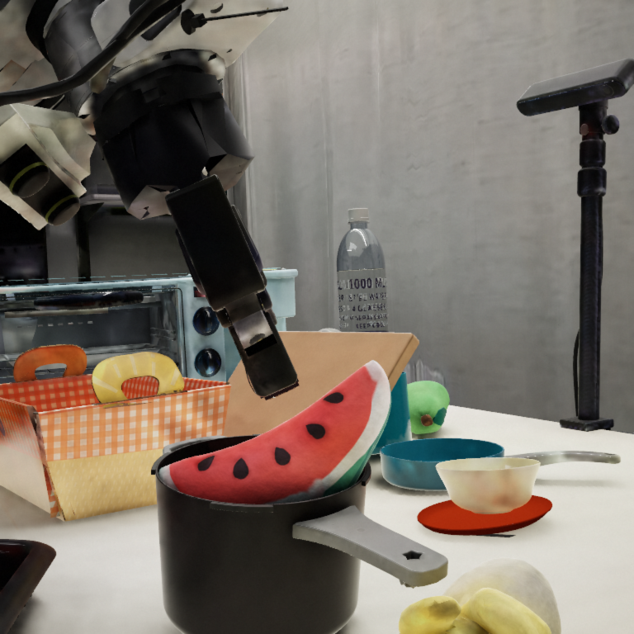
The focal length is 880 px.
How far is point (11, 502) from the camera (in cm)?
81.0
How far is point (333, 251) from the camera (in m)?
2.220
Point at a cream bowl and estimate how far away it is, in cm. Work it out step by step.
Pixel: (470, 489)
Edge pixels: (445, 485), (534, 485)
Apparent span = 534 − 445 = 89 px
Physical span ≈ 6.6 cm
Depth = focal length × physical span ÷ apparent span = 880 × 6.6 ÷ 89 = 65.3 cm
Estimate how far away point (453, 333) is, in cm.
186.3
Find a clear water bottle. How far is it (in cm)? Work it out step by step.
Pixel: (358, 293)
Edge pixels: (337, 278), (385, 275)
Apparent span = √((385 − 337)² + (278 − 275)²) = 48 px
Physical span ≈ 7.0 cm
Depth = focal length × physical span ÷ apparent span = 880 × 7.0 ÷ 48 = 128.3 cm
